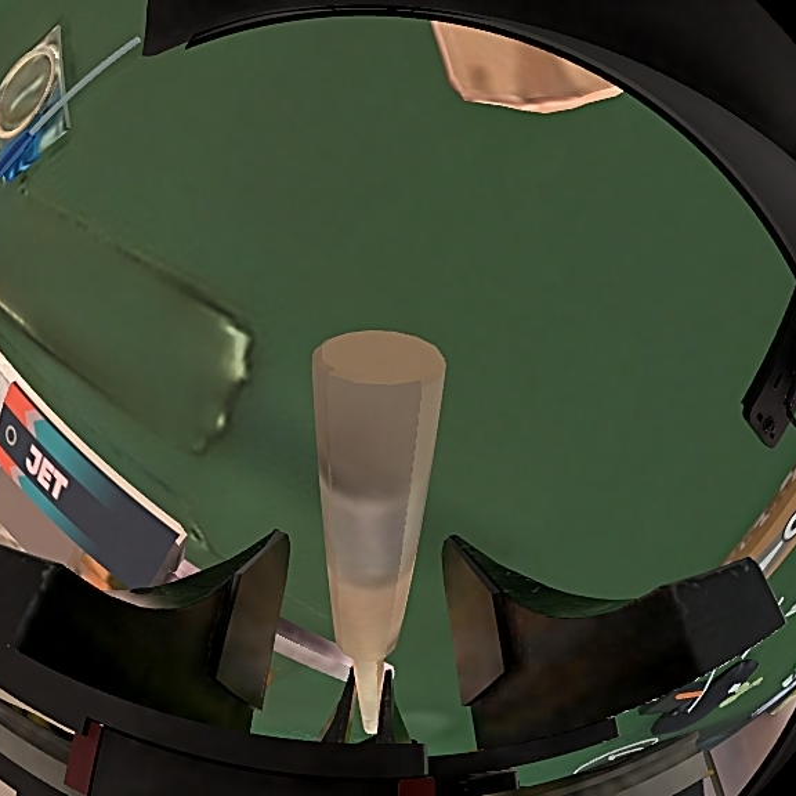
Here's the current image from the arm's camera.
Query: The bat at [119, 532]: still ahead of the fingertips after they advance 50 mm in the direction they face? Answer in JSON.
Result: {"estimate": true}
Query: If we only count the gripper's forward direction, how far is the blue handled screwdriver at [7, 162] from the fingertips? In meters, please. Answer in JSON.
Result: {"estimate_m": 0.186}
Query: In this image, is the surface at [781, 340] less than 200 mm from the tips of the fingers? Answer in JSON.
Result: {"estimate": false}
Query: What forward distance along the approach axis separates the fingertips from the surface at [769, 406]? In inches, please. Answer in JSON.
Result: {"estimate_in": 3.0}
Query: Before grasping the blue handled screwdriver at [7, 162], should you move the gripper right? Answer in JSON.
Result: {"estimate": false}
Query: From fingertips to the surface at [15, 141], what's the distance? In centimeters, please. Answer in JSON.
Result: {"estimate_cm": 40.6}
